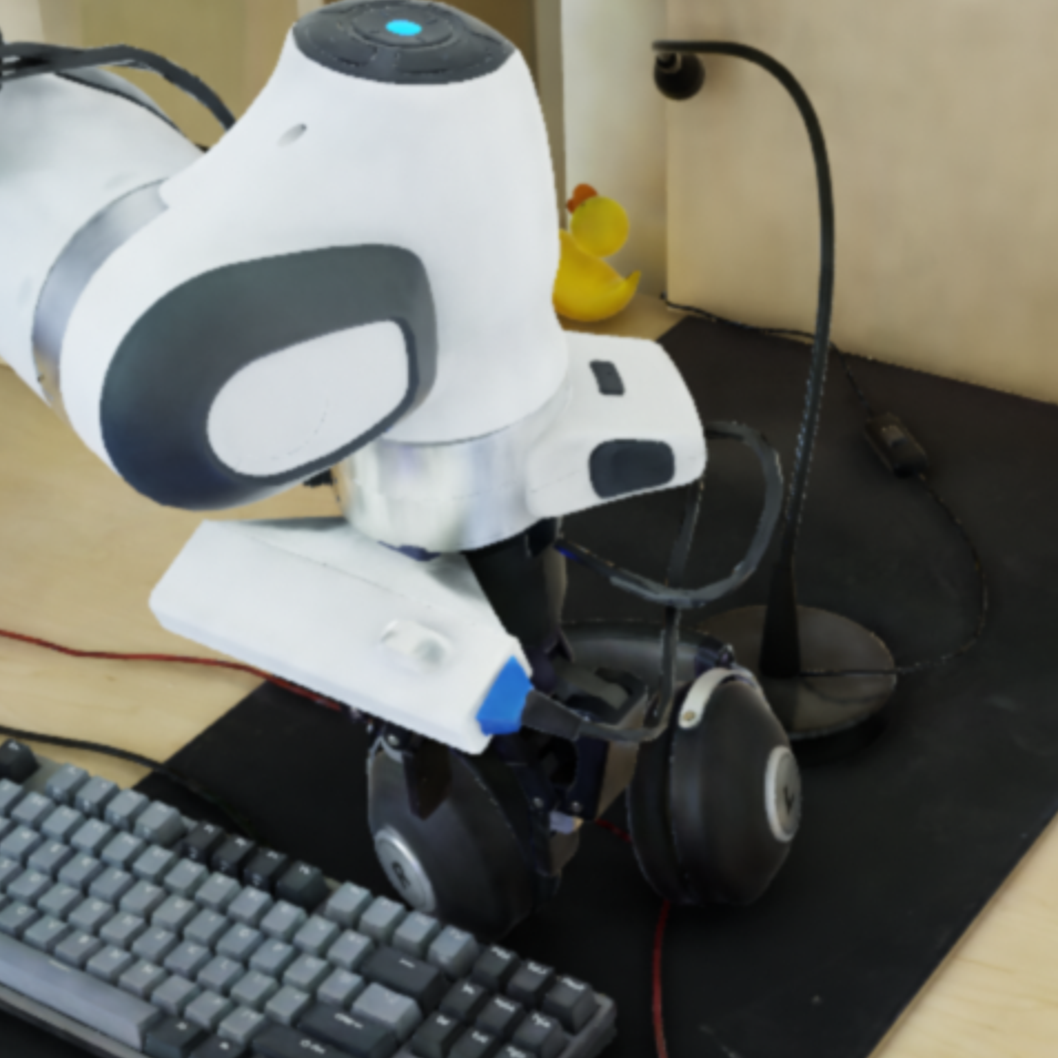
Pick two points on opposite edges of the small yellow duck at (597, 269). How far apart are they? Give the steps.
True size ≈ 8.0 cm
Edges: (591, 321), (606, 197)
Apparent size = sqrt((606 - 591)^2 + (321 - 197)^2) = 125 px
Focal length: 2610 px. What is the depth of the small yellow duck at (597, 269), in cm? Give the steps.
Distance = focal length * true size / apparent size = 2610 * 8.0 / 125 = 167.0 cm
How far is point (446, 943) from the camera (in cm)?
114.7
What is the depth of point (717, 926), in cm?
121.0
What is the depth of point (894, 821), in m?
1.272
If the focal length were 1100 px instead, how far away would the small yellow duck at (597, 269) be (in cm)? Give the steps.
Distance = focal length * true size / apparent size = 1100 * 8.0 / 125 = 70.4 cm
